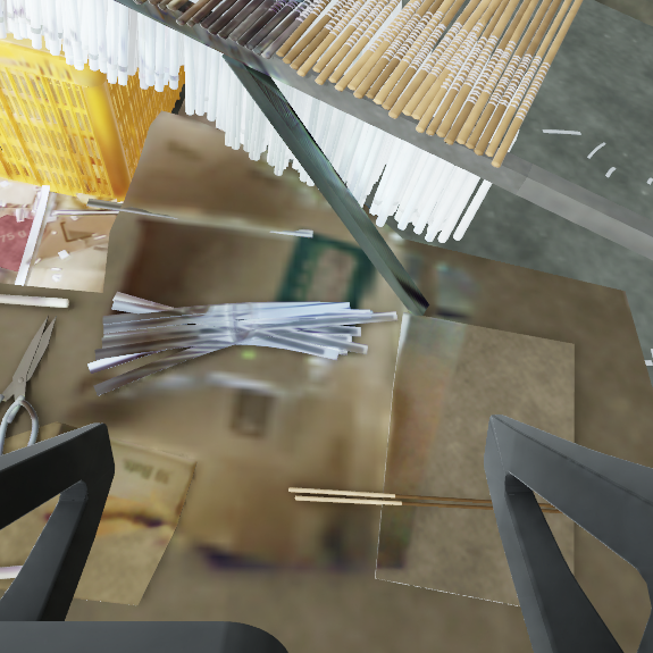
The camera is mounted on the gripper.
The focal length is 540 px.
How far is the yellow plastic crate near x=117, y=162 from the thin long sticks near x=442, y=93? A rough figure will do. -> 77 cm
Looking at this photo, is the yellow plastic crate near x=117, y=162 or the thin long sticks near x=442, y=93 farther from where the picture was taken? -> The yellow plastic crate
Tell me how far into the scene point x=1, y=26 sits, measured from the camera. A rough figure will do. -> 80 cm
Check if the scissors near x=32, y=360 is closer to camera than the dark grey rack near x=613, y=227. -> No
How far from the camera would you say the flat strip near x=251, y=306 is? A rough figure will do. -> 76 cm
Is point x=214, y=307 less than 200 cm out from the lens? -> Yes
